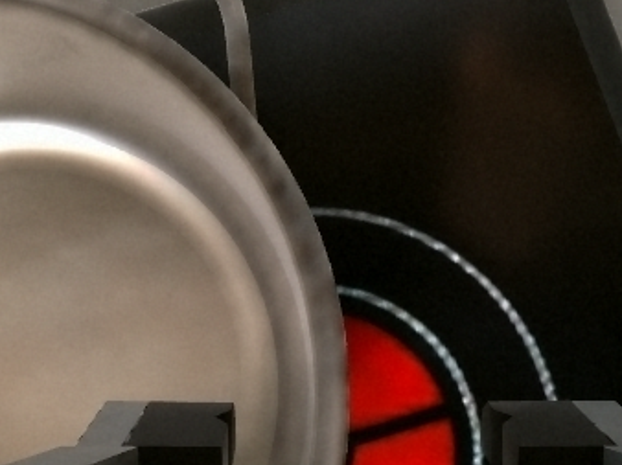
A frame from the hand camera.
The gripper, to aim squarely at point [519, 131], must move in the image up.
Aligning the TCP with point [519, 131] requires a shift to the right.
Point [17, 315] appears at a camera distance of 16.5 centimetres.
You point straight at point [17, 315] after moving 6.0 centimetres to the left and 0.4 centimetres up.
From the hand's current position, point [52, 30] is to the left.
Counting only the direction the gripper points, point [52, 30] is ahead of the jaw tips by 3.2 centimetres.
